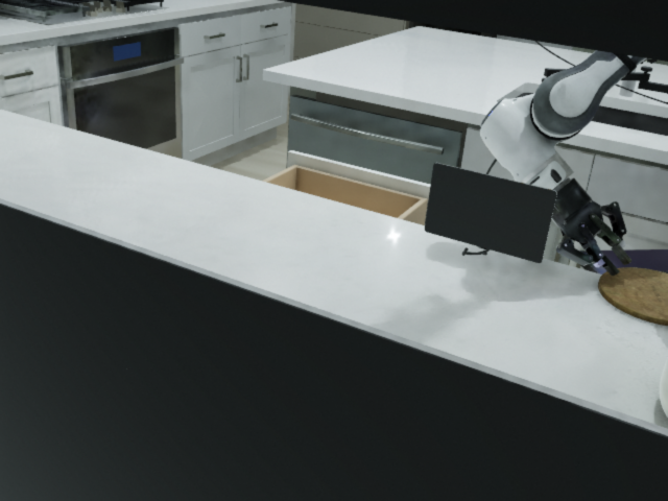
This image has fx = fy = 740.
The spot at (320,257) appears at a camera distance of 4.3 ft.
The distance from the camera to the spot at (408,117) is 8.2 ft.
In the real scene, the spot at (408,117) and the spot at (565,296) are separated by 4.4 ft, point to point.
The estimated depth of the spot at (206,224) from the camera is 4.6 ft.
